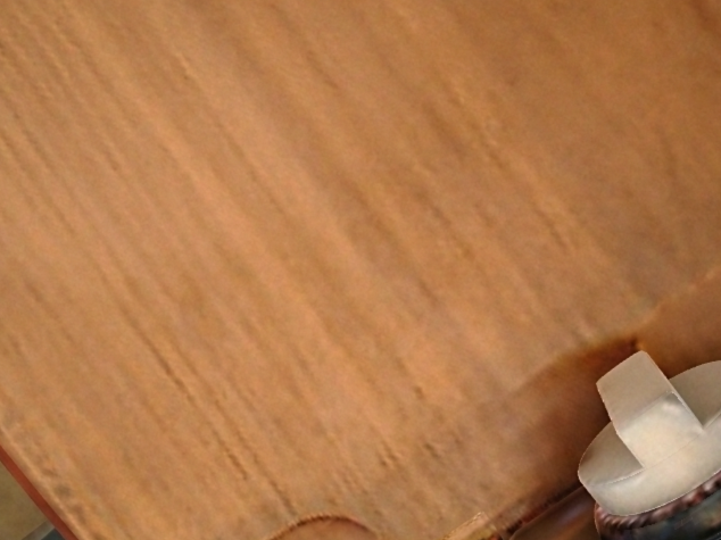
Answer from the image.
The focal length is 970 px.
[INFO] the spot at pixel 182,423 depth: 16.7 centimeters
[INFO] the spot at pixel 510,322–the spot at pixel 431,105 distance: 3.7 centimeters
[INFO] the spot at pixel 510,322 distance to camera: 15.8 centimeters
